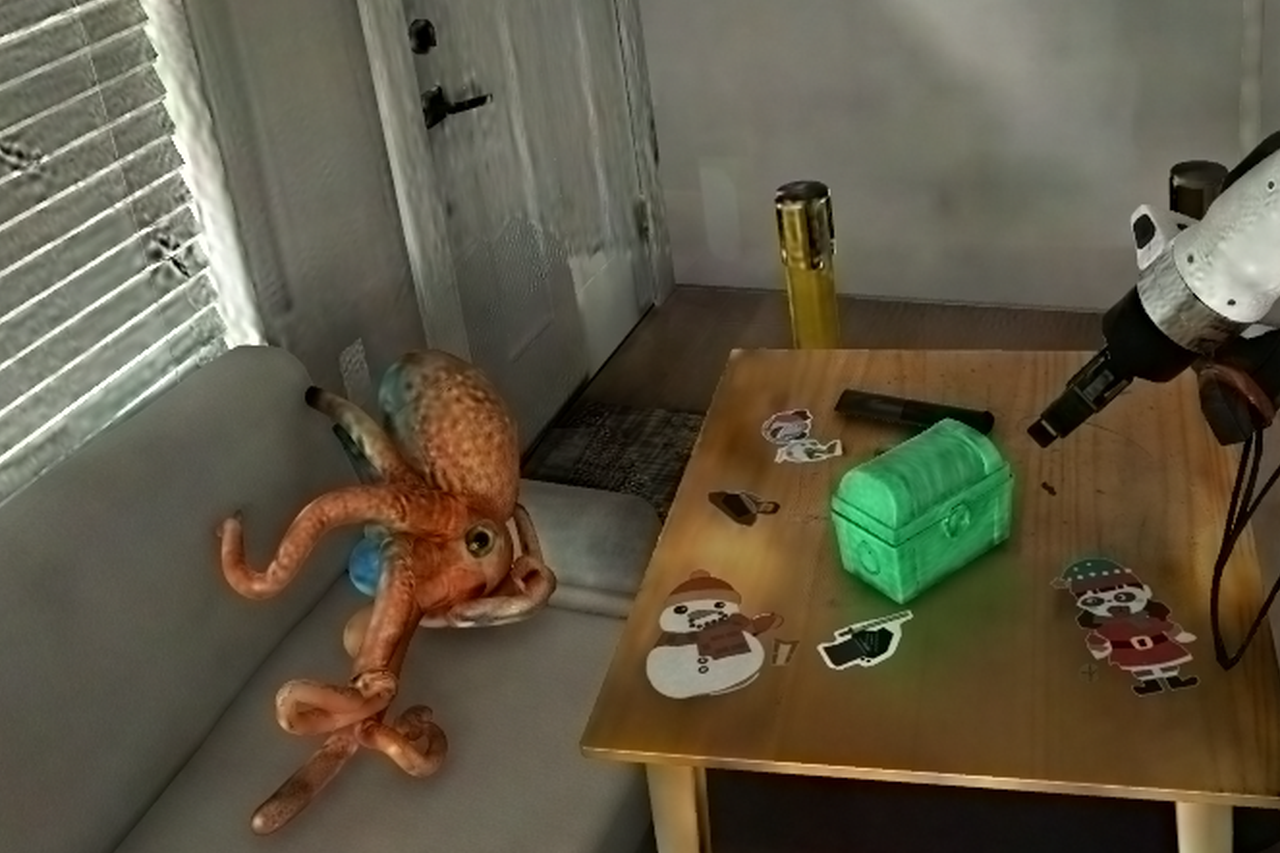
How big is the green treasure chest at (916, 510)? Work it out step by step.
Real span ≈ 15.7 cm
Opposite edges: (841, 559), (1001, 457)
Apparent span = √((1001 - 841)² + (559 - 457)²) = 190 px
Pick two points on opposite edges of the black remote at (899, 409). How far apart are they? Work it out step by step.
Real span ≈ 15.5 cm
Opposite edges: (837, 399), (994, 425)
Apparent span = √((994 - 837)² + (425 - 399)²) = 159 px
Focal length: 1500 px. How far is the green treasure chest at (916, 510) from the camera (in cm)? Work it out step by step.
Depth = focal length × real span / apparent span = 1500 × 15.7 / 190 = 123.9 cm
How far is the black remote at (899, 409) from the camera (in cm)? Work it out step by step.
Depth = focal length × real span / apparent span = 1500 × 15.5 / 159 = 146.2 cm
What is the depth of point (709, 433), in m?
1.479
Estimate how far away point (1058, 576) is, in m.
1.216
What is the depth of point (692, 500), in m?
1.374
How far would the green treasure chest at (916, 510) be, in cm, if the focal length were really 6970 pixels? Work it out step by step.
Depth = focal length × real span / apparent span = 6970 × 15.7 / 190 = 575.9 cm
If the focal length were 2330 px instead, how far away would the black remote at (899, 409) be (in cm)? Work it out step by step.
Depth = focal length × real span / apparent span = 2330 × 15.5 / 159 = 227.1 cm
